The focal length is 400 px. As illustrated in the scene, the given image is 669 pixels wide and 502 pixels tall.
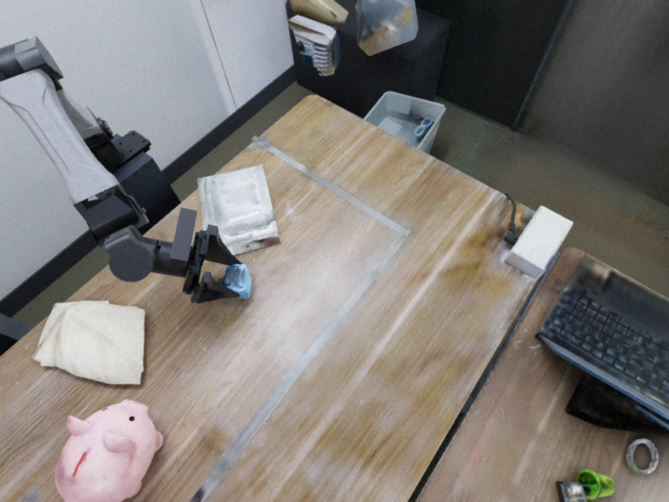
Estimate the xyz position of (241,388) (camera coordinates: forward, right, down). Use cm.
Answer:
(71.4, -16.4, 24.3)

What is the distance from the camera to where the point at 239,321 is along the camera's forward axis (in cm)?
77.6

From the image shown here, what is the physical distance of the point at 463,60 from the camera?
6.584 ft

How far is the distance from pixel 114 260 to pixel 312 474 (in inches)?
17.62

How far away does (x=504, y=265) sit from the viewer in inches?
31.78

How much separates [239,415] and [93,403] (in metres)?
0.260

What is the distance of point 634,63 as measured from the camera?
1.614 m

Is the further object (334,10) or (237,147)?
(237,147)

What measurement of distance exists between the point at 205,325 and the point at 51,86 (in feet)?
1.481

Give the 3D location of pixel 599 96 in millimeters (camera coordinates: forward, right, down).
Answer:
(1792, 1215, -707)

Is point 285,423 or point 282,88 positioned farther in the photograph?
point 282,88

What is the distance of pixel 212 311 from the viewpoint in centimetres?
78.8

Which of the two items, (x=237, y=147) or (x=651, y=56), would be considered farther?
(x=237, y=147)

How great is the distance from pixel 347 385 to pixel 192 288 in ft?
1.070

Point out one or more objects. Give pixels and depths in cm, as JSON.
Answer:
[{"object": "round ring", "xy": [630, 450], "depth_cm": 65.6}, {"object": "folded beige cloth", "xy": [111, 335], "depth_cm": 74.7}, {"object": "silver zip bag", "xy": [226, 194], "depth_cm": 90.2}, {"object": "black laptop", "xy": [668, 364], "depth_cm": 71.4}, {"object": "pink piggy bank", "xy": [126, 430], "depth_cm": 59.4}, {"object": "small green cup", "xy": [593, 487], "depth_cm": 64.1}]

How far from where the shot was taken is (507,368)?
0.744m

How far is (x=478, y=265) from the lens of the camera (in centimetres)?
81.0

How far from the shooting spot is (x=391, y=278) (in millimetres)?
805
